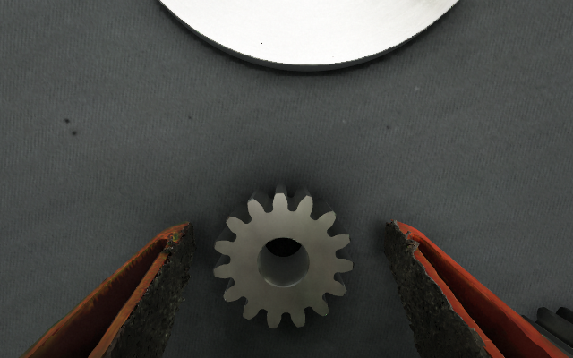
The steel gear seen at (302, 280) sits 90 mm from the camera.
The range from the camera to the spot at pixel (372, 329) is 119 mm.
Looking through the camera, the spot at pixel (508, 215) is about 115 mm away.
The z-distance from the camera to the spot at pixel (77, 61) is 108 mm.
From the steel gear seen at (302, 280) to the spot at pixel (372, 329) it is 50 mm.
